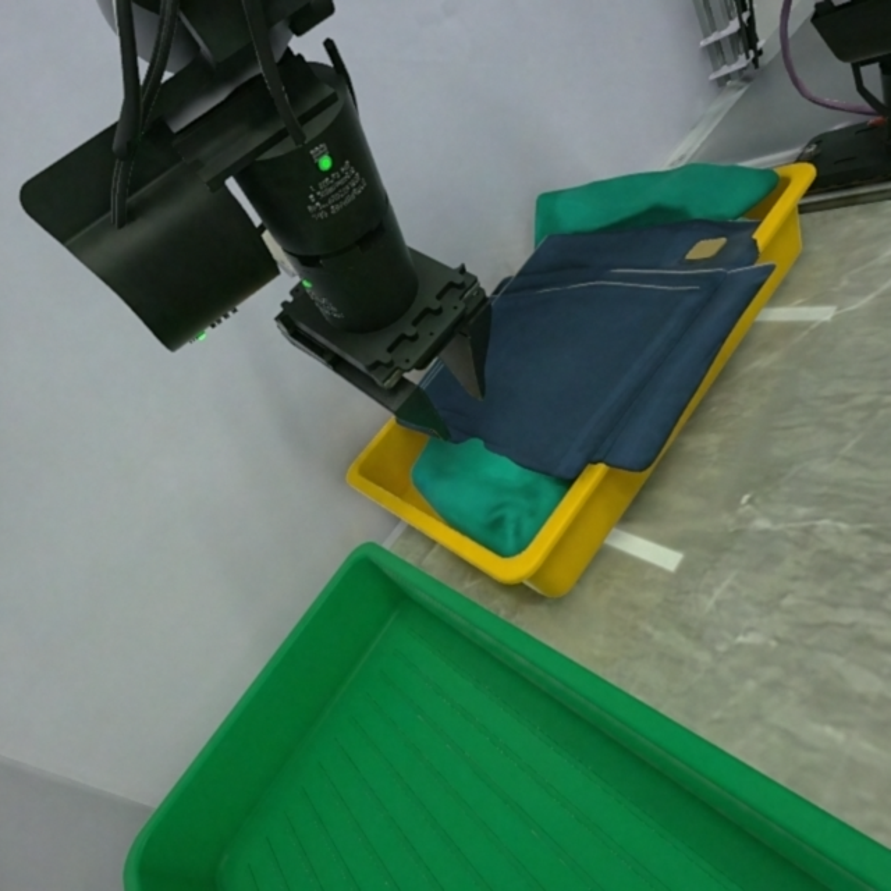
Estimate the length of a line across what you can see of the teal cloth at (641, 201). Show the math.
Physical size ≈ 22.6 cm
Opposite edges: (534, 216), (778, 184)
Apparent size = √((778 − 534)² + (216 − 184)²) = 246 px
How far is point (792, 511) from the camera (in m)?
0.29
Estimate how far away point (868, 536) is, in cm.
25.8
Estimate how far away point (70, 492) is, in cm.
39.0
